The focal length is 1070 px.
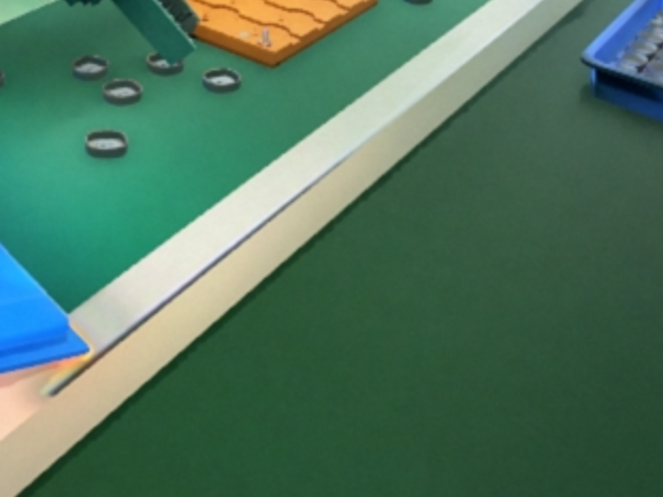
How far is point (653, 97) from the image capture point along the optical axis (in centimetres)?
94.3

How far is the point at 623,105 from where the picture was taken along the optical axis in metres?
0.964

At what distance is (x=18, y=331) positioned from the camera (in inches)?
20.46

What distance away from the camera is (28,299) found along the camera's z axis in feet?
1.739

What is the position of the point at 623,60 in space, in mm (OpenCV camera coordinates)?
(260, -167, 987)

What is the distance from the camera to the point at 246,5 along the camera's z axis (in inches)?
36.25

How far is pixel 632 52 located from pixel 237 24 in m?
0.371

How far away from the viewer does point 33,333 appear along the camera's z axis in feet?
1.724

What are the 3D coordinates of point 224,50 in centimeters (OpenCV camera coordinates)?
(-8.7, -16.1, 87.0)

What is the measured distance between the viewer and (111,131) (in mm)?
729

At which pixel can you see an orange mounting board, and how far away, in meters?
(342, 1), 0.946 meters

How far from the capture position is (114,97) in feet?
2.525
